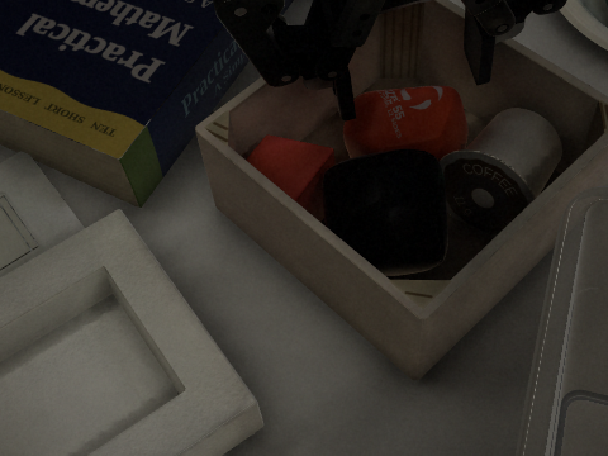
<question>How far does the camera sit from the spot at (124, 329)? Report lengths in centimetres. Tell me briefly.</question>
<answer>About 37.3 centimetres from the camera.</answer>
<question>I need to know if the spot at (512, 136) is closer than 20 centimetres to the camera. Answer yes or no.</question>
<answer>no</answer>
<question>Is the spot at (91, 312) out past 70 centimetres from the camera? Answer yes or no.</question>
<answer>no</answer>
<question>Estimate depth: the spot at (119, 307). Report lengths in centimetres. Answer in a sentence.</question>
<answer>It's about 37.9 centimetres away.</answer>
